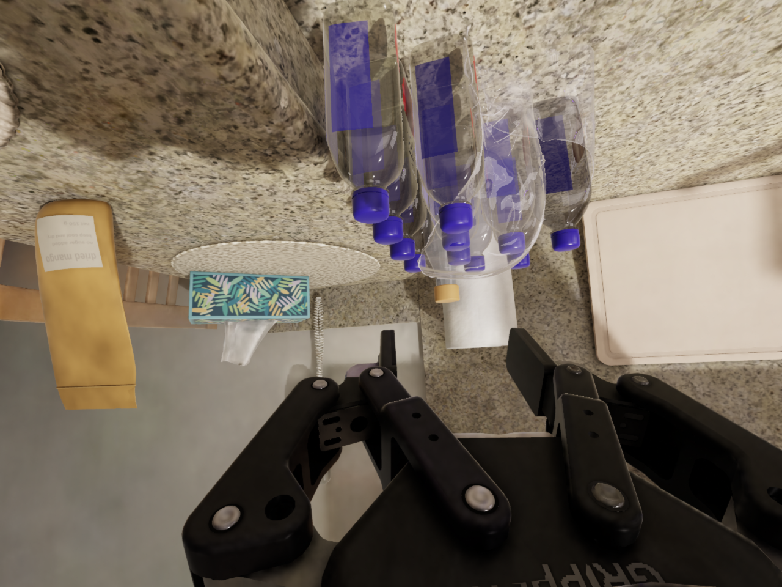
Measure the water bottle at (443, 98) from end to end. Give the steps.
Physical size ≈ 15.6 cm
Opposite edges: (438, 37), (454, 202)
Apparent size = √((454 − 438)² + (202 − 37)²) = 166 px
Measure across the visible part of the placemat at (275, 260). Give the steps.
Physical size ≈ 36.2 cm
Opposite edges: (179, 252), (378, 270)
Apparent size = √((378 − 179)² + (270 − 252)²) = 200 px
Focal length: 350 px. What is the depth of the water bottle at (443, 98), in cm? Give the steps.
Distance = focal length × physical size ÷ apparent size = 350 × 15.6 ÷ 166 = 32.9 cm
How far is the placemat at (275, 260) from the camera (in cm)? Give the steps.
Distance = focal length × physical size ÷ apparent size = 350 × 36.2 ÷ 200 = 63.4 cm
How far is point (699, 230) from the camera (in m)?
0.704
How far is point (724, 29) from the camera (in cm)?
34.4
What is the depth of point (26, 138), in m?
0.268
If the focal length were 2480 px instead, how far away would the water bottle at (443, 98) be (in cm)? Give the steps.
Distance = focal length × physical size ÷ apparent size = 2480 × 15.6 ÷ 166 = 233.1 cm
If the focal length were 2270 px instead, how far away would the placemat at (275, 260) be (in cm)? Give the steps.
Distance = focal length × physical size ÷ apparent size = 2270 × 36.2 ÷ 200 = 410.9 cm
